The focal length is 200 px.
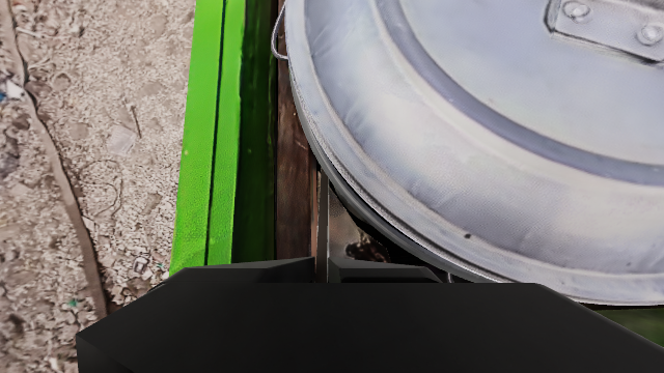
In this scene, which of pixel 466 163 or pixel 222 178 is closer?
pixel 466 163

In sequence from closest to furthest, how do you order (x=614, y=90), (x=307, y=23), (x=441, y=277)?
(x=614, y=90) < (x=307, y=23) < (x=441, y=277)

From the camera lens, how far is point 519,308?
2.8cm

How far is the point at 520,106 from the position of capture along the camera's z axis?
0.068m

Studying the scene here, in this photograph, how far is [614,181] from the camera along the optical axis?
2.59 inches

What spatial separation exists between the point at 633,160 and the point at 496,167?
0.039 m

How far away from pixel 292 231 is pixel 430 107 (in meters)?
0.120

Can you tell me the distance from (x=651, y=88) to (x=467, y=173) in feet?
0.208

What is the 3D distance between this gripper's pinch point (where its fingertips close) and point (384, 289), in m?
0.084

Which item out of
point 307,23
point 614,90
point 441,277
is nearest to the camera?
point 614,90

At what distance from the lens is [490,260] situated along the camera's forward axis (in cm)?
7.8

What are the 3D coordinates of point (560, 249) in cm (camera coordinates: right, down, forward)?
(8.5, 2.3, 7.4)

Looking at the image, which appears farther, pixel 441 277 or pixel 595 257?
pixel 441 277

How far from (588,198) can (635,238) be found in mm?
24

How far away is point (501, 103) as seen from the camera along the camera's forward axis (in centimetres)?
6.9

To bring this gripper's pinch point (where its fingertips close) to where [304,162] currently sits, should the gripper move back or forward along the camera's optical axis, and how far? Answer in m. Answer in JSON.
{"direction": "forward", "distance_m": 0.050}

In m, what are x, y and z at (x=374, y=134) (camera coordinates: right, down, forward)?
(0.017, -0.022, 0.083)

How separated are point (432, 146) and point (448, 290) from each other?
0.188 feet

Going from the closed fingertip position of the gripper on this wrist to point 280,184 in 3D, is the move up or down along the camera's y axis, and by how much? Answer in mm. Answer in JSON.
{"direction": "up", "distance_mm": 46}

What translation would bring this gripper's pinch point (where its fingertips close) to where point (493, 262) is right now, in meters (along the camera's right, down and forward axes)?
(0.068, -0.016, -0.032)

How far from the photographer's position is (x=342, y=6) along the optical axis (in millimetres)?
87

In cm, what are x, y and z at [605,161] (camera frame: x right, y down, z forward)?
(8.8, -0.8, 6.4)

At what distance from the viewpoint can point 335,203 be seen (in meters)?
0.181

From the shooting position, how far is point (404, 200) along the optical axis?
84 millimetres

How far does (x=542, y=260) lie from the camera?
0.077m

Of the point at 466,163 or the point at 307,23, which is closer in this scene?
the point at 466,163
